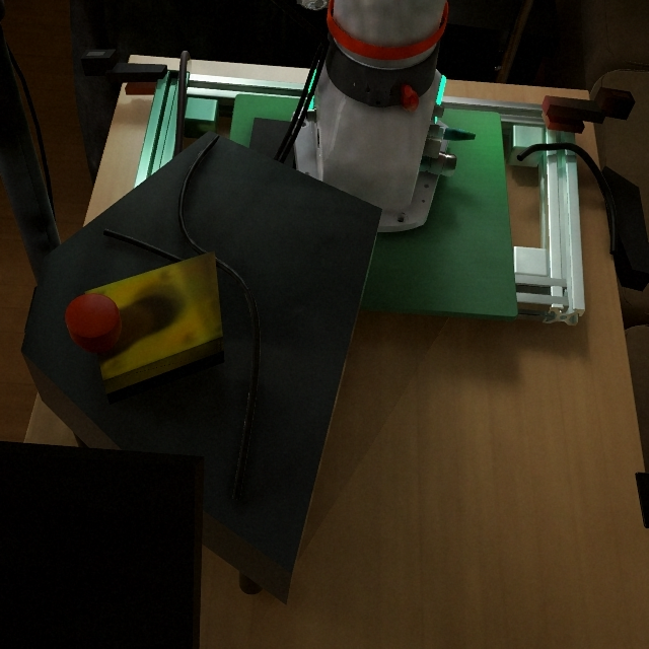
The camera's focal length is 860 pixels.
Q: How far does point <634, 12> lie from the point of view of this shot?
A: Depth: 5.5 ft.
Q: How far does point <176, 161> lie from the point of view of this shot?
A: Depth: 2.7 ft.
Q: How far does point <17, 316> lie from the point of view of this shot?
A: Depth: 5.7 ft.
Q: How far does point <546, 442> lie from the point of view of this shot?
A: Depth: 2.9 ft.
Q: How far does point <25, 403> lie from the point of view of this shot?
A: Depth: 5.4 ft.
Q: How far does point <217, 40> lie from the point of view of this shot?
A: Depth: 4.9 ft.
